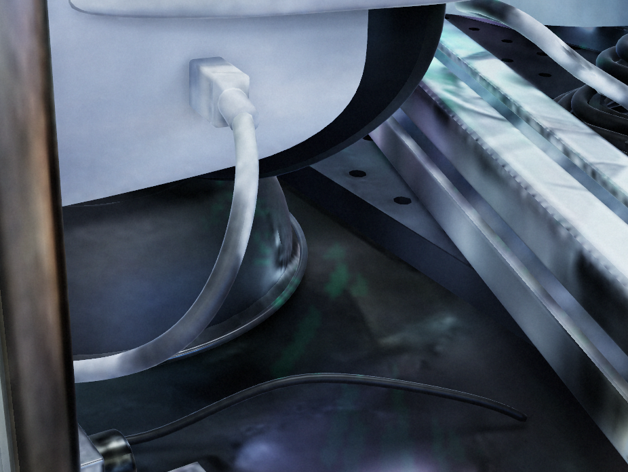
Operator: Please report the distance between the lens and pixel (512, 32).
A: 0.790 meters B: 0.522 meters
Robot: B: 0.522 meters
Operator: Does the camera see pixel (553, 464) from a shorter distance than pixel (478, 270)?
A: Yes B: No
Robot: A: Yes
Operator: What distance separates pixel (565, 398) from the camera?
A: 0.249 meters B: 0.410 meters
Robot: A: 0.249 meters
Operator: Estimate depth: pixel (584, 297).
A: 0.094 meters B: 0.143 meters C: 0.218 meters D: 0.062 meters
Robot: C: 0.218 meters
